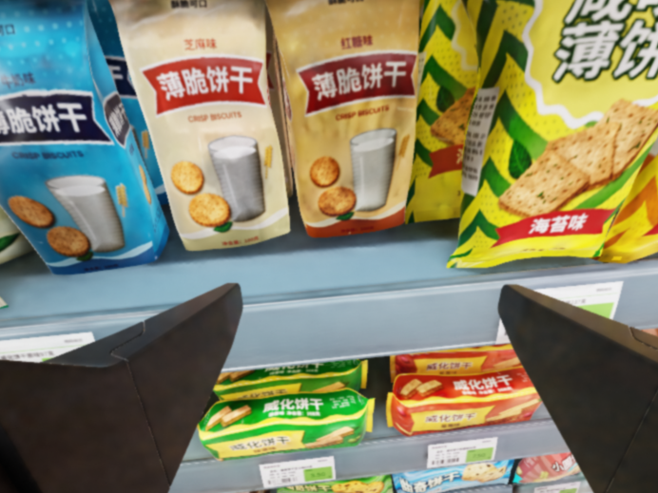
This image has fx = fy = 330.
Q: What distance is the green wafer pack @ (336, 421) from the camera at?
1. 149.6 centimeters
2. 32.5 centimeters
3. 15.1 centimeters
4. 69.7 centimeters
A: 2. 32.5 centimeters
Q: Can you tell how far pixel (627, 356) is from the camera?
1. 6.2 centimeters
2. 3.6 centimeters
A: 1. 6.2 centimeters
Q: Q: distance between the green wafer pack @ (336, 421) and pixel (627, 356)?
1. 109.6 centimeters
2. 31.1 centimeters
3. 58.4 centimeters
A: 2. 31.1 centimeters
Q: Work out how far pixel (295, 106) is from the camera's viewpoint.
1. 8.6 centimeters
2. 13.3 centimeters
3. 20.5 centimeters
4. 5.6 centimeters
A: 3. 20.5 centimeters
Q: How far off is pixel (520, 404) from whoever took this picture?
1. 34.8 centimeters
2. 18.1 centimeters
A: 1. 34.8 centimeters
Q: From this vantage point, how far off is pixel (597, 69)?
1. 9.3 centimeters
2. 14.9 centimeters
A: 2. 14.9 centimeters
